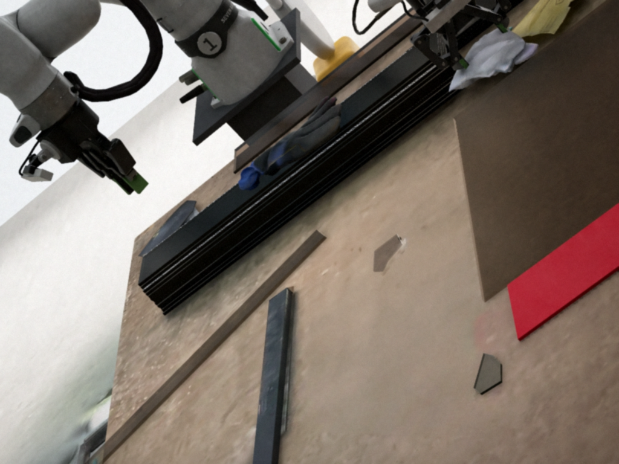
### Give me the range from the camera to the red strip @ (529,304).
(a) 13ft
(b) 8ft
b

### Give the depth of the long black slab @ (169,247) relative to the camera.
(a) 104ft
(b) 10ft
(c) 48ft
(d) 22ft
b

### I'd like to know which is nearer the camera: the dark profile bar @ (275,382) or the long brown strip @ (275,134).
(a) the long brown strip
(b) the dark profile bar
b

